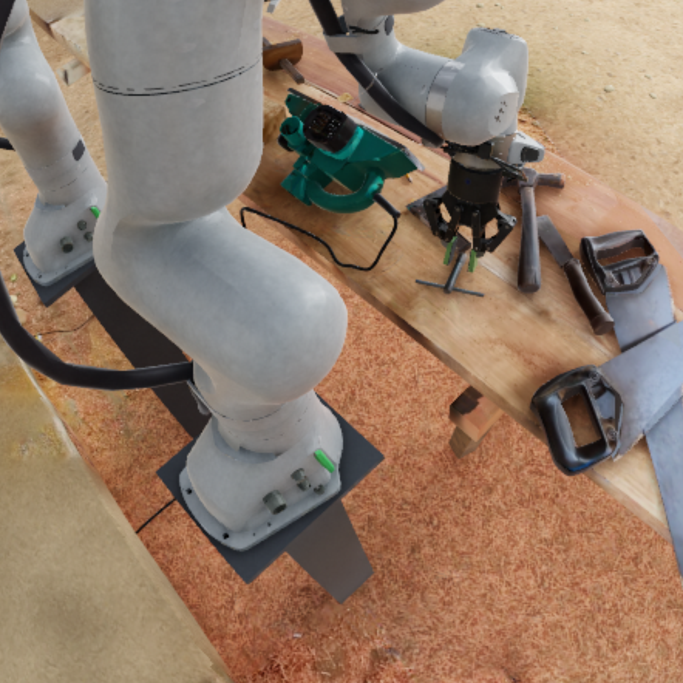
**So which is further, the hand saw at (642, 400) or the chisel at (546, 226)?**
chisel

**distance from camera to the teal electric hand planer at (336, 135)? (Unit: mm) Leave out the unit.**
859

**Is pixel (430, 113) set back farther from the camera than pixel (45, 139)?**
no

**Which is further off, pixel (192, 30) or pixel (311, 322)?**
pixel (311, 322)

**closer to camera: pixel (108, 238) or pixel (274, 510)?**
pixel (108, 238)

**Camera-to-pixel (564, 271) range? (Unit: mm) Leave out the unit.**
842

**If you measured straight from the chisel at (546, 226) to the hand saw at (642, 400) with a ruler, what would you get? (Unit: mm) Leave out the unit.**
342

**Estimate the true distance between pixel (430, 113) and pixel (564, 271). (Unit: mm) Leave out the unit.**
364

